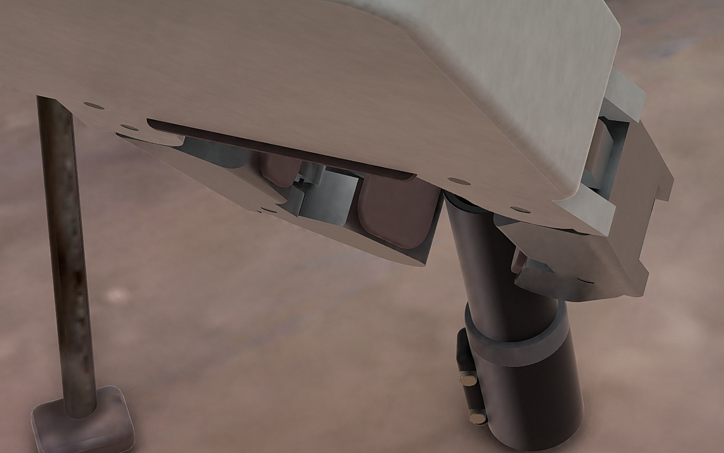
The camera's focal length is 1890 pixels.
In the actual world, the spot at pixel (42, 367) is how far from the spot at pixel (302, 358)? 99 mm
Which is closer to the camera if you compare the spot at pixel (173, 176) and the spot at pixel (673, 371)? the spot at pixel (673, 371)
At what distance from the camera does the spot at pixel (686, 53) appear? 823 mm
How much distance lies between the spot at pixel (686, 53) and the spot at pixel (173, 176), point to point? 230 mm
